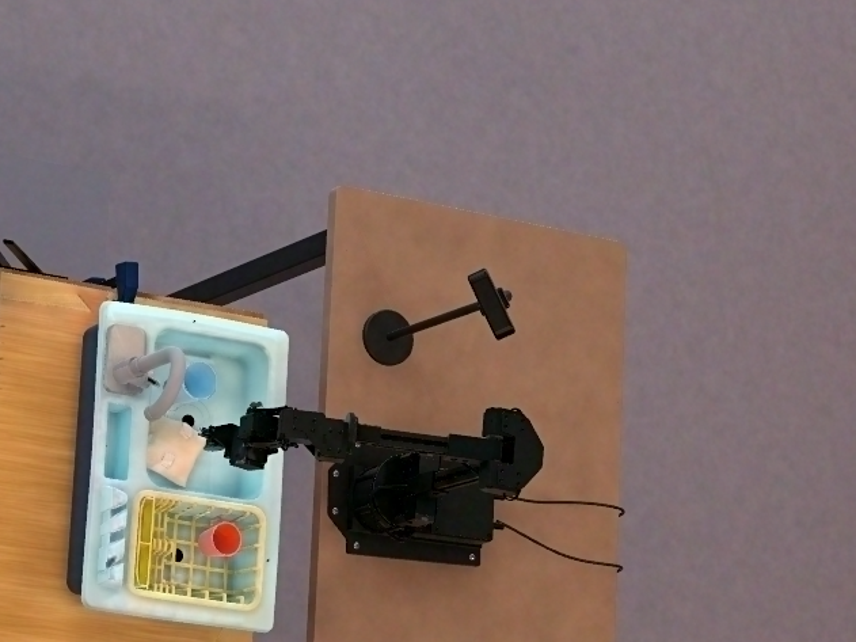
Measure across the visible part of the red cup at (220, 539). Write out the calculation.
Actual span: about 5.5 cm
Edges: (198, 539), (241, 539)
Span in the image = 241 - 198 = 43 px
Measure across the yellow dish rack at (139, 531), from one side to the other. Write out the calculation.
Actual span: about 13.5 cm
Edges: (189, 603), (204, 498)
Span in the image = sqrt((204 - 189)^2 + (603 - 498)^2) = 106 px
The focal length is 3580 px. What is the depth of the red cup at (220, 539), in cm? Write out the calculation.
Depth = focal length * actual span / span in the image = 3580 * 5.5 / 43 = 457.9 cm
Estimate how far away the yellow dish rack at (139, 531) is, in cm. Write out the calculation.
Depth = focal length * actual span / span in the image = 3580 * 13.5 / 106 = 455.9 cm
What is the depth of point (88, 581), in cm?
439.6
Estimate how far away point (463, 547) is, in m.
4.787
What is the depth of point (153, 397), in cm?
455.5
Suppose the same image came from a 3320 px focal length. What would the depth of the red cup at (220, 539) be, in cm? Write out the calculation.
Depth = focal length * actual span / span in the image = 3320 * 5.5 / 43 = 424.7 cm
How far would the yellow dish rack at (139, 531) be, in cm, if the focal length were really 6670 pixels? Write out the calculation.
Depth = focal length * actual span / span in the image = 6670 * 13.5 / 106 = 849.5 cm
